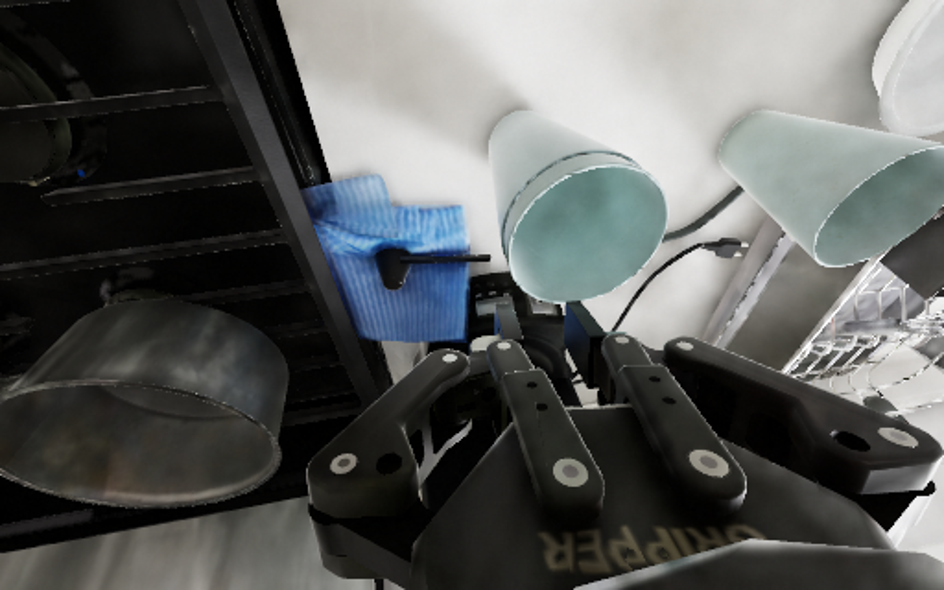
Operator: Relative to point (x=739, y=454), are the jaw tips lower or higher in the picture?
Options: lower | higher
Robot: higher
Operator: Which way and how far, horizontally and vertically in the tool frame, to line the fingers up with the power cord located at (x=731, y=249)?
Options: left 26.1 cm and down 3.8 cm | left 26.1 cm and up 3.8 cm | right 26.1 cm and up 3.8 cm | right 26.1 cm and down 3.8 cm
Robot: right 26.1 cm and down 3.8 cm
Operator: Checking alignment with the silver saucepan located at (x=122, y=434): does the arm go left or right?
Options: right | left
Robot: left
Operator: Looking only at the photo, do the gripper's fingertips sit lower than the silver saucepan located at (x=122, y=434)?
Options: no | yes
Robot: no
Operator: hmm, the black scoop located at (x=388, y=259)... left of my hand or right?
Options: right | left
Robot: left
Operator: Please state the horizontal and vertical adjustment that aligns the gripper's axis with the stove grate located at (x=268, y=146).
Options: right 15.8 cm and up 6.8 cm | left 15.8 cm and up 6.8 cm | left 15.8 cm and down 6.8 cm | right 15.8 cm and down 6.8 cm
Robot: left 15.8 cm and up 6.8 cm
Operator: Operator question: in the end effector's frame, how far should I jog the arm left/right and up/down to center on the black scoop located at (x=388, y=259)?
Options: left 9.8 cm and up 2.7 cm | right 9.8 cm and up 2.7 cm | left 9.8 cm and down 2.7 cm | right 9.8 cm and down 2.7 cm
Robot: left 9.8 cm and down 2.7 cm
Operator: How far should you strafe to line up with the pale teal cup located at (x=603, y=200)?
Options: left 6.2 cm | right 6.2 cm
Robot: right 6.2 cm
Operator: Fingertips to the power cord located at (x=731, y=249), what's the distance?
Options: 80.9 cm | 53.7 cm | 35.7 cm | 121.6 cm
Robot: 35.7 cm
